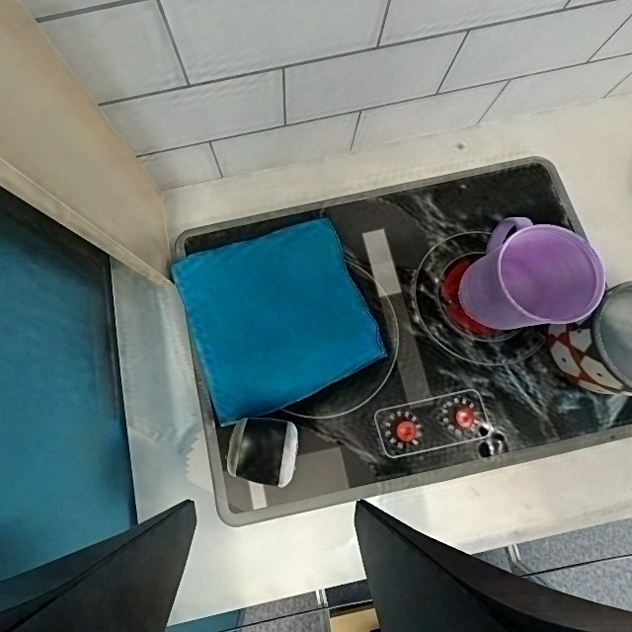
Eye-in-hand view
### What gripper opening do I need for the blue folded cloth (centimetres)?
10.9 centimetres

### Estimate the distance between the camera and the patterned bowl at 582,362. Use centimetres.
16.9 centimetres

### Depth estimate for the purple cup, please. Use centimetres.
16.5 centimetres

